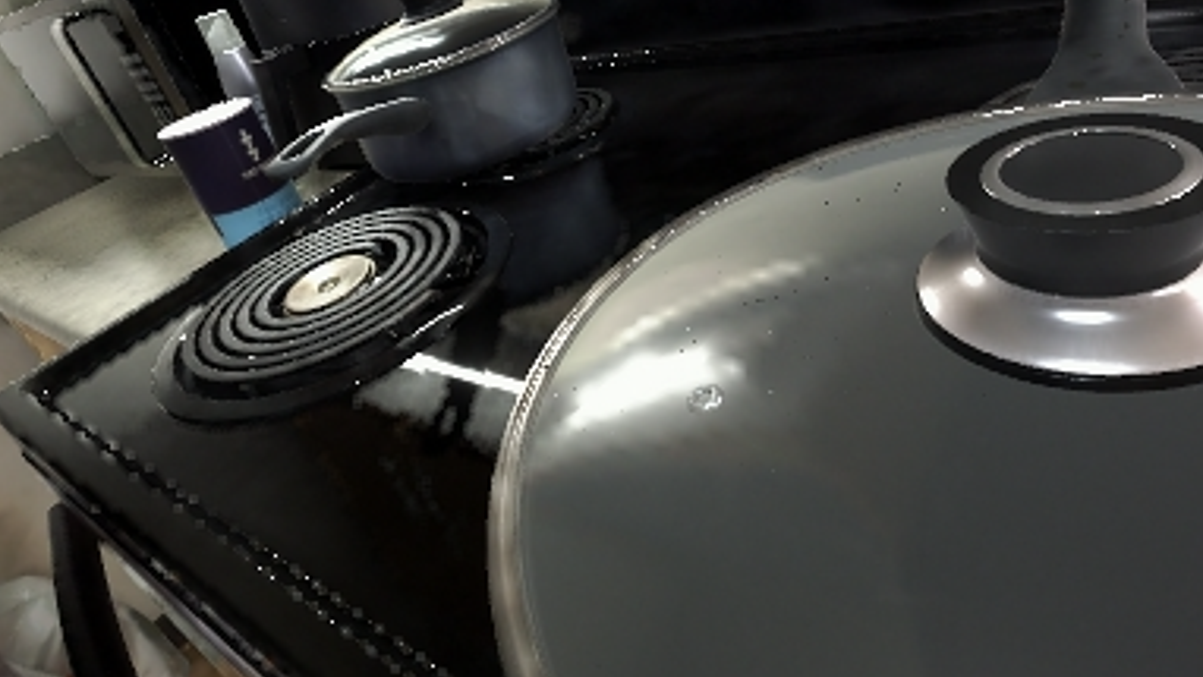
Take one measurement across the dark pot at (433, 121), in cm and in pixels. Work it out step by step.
Physical size ≈ 7.6 cm
Edges: (405, 79), (442, 178)
Apparent size = √((442 − 405)² + (178 − 79)²) = 106 px
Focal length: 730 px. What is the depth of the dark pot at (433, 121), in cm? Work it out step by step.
Distance from the camera = focal length × physical size ÷ apparent size = 730 × 7.6 ÷ 106 = 52.3 cm
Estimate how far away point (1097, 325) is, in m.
0.127
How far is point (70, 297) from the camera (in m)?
0.782
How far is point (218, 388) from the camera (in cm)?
45.3
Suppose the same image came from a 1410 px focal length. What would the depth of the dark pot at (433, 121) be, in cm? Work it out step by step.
Distance from the camera = focal length × physical size ÷ apparent size = 1410 × 7.6 ÷ 106 = 101.1 cm
